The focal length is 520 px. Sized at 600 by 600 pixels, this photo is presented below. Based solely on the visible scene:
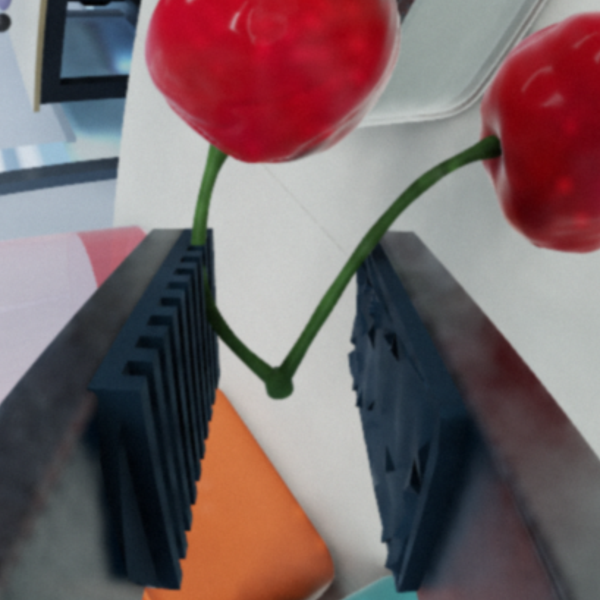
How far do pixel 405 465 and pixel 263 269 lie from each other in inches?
13.10

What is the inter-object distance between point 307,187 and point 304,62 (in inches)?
10.60

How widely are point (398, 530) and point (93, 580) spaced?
2.6cm

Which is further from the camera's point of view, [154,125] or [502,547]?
[154,125]

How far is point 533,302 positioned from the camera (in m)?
0.203

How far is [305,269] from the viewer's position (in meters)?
0.330

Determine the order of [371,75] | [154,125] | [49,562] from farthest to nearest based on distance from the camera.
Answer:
[154,125], [371,75], [49,562]

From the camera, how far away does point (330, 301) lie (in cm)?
6.4

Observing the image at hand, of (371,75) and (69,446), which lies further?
(371,75)

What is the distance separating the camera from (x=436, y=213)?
9.30 inches

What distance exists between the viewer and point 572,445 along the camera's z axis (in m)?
0.029

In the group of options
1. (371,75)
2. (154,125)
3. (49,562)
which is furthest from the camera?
(154,125)

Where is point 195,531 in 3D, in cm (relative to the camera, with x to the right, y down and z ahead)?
(-7.7, 17.2, 35.3)

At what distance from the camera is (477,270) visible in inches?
8.82

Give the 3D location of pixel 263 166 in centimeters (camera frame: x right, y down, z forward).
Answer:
(-2.5, -9.1, 34.4)

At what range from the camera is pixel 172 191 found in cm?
47.8

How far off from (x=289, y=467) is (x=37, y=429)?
0.395 metres

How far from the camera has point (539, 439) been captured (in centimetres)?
3.0

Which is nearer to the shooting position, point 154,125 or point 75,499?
point 75,499

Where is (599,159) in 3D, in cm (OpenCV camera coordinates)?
(3.1, -1.4, 4.6)

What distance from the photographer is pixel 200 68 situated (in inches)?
1.81

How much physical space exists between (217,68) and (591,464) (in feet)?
0.148
